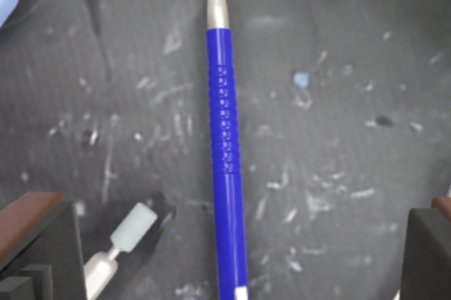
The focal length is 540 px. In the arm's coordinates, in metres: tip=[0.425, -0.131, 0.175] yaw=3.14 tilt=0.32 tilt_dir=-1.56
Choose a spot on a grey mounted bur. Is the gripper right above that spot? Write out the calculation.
Grey mounted bur: pixel (141, 215)
Spot straight below the gripper: (251, 234)
Error right in the picture ≈ -0.027 m
Error up in the picture ≈ 0.005 m
Picture right, in the arm's axes = (cos(yaw), sin(yaw)) = (cos(3.14), sin(3.14)) = (-1.000, 0.002)
Picture up, in the arm's axes = (-sin(yaw), cos(yaw)) = (-0.002, -1.000)
Move = error right * picture right + error up * picture up = -0.027 * (-1.000, 0.002) + 0.005 * (-0.002, -1.000) = (0.027, -0.005) m
Goal = tip + move = (0.425, -0.131) + (0.027, -0.005) = (0.452, -0.136) m
Length of the move = sqrt(0.027^2 + (-0.005)^2) = 0.027 m
Lined up (within 0.02 m)? 0.027 >= 0.02, so no
